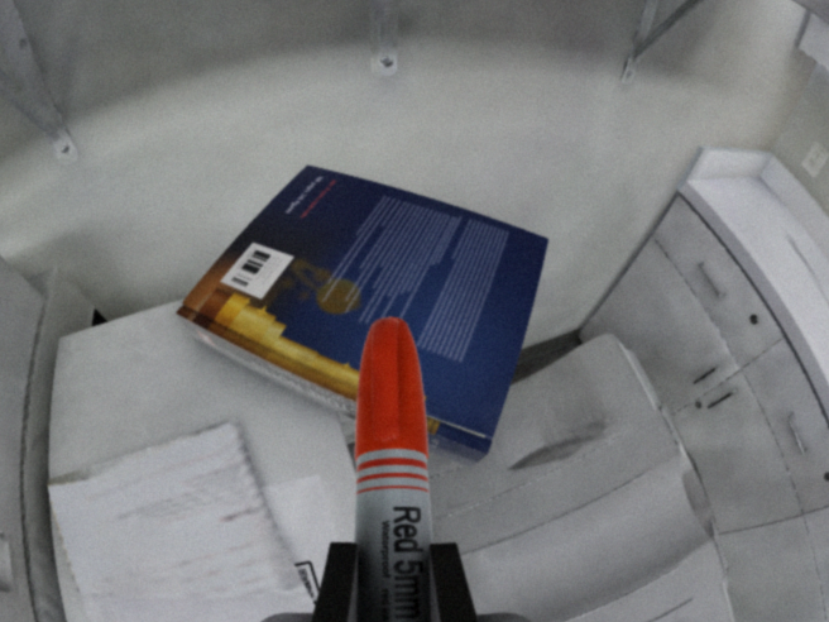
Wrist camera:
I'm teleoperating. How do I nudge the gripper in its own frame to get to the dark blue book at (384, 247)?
left by 0.5 cm / up by 11.7 cm / forward by 20.4 cm

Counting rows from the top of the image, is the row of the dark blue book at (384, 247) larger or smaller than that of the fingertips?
smaller

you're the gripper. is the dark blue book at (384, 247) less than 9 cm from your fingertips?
no

